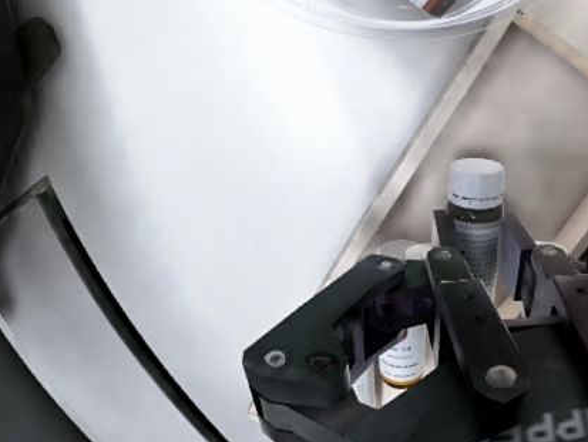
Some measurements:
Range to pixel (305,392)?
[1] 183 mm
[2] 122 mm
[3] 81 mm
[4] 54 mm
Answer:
3
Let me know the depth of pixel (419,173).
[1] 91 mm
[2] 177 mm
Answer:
2
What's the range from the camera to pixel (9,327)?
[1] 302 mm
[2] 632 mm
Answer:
1
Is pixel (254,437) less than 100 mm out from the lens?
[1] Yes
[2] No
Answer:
2
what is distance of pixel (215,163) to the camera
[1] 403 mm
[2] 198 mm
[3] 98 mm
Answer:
2
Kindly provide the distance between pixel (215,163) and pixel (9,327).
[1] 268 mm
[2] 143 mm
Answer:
1
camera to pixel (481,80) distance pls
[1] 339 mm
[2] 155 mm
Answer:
2
